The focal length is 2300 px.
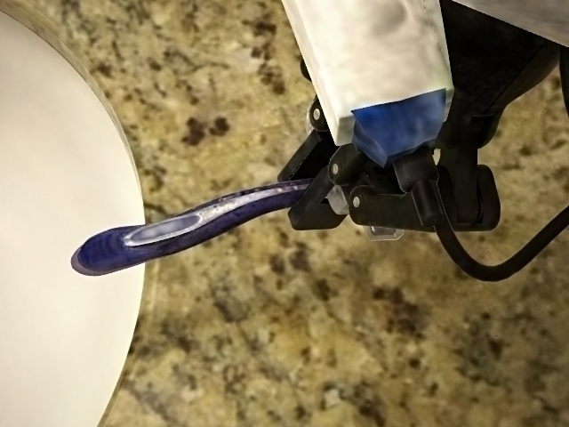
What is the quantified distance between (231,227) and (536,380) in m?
0.141

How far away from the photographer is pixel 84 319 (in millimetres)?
1038

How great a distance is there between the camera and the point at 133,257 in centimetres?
88.2

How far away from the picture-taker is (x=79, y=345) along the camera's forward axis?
103.4 centimetres

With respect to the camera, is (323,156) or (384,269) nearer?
(323,156)

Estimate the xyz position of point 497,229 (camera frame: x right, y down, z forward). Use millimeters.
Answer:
(88, 7, 952)

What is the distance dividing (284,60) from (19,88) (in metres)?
0.147

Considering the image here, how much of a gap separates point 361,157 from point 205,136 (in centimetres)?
14.7

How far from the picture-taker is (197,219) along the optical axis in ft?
2.896

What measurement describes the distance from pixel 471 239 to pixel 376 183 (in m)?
0.117

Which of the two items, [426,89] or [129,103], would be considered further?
[129,103]

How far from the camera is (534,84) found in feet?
2.594

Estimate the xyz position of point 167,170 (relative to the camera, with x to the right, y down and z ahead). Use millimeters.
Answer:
(-49, -18, 963)

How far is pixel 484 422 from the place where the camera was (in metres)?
0.910

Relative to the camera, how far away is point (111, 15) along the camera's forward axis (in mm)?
1000

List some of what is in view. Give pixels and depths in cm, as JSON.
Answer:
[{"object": "purple razor", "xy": [174, 233], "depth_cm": 88.3}]

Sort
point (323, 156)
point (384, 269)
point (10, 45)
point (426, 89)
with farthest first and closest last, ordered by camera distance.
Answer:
1. point (10, 45)
2. point (384, 269)
3. point (323, 156)
4. point (426, 89)

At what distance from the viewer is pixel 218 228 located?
881 mm
